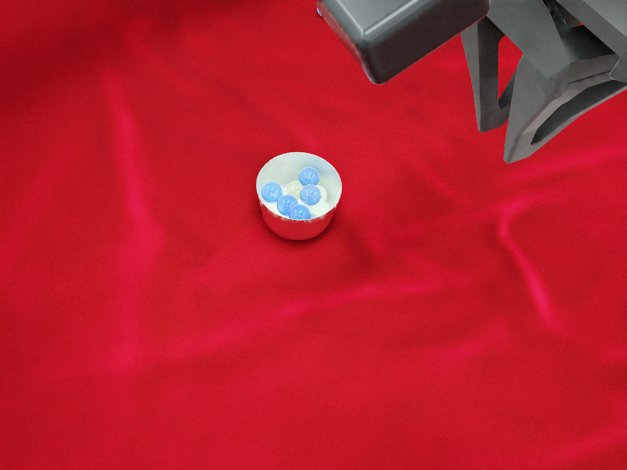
- the point at (385,172) depth value: 38.1 centimeters
- estimated depth of the point at (195,342): 30.4 centimeters
- more distant: the point at (29,411) or the point at (618,320): the point at (618,320)
- depth reading for the point at (533,192): 38.1 centimeters
- measured depth of the point at (244,7): 46.9 centimeters
- lens-to-point at (543,252) distance: 35.4 centimeters
